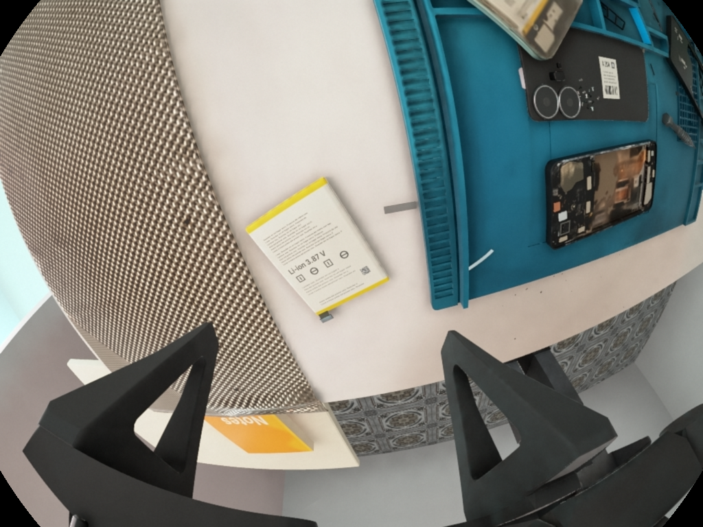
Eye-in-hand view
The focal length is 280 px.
Compute the depth of the open phone chassis at (587, 186) in camera coordinates. A rough figure will do. Say it as you would aloud. Sixteen centimetres
Looking at this photo, is point (34, 236) farther from the camera than point (526, 97)? Yes
Judge whether the white battery at (331, 239) lies more than 36 centimetres away from the camera. No
